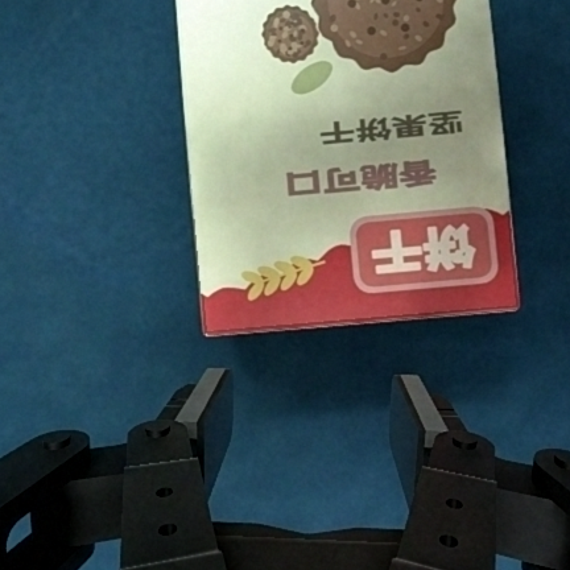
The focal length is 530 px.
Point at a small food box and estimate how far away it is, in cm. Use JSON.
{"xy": [363, 194], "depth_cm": 16.5}
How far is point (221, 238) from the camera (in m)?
0.165
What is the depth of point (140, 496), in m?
0.079
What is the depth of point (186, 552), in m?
0.067
